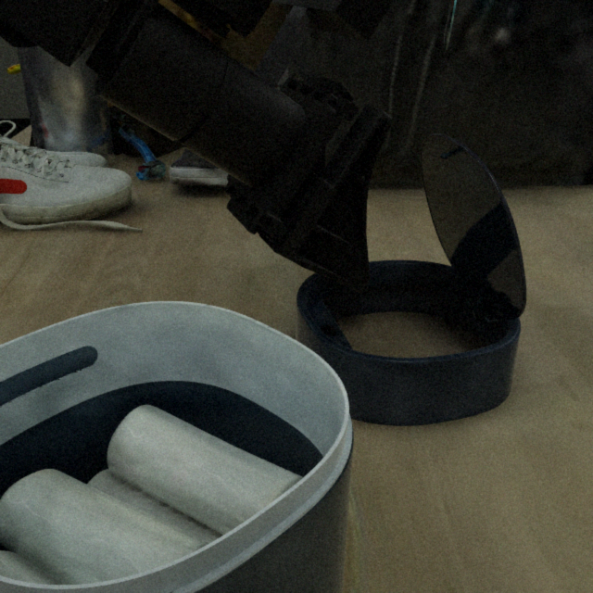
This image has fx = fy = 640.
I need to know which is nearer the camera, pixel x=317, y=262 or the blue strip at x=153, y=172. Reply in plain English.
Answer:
Pixel x=317, y=262.
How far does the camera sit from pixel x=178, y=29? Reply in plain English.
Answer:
About 32.5 cm.
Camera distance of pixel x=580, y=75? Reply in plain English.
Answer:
It's about 69.1 cm away.
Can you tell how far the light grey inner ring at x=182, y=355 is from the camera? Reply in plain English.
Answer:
27.9 cm.
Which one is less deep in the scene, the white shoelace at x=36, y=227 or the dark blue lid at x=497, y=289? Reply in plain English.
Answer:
That would be the dark blue lid.
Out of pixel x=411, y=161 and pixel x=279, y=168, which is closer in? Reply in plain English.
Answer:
Pixel x=279, y=168 is closer.
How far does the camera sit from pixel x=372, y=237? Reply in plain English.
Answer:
Maybe 61.5 cm.
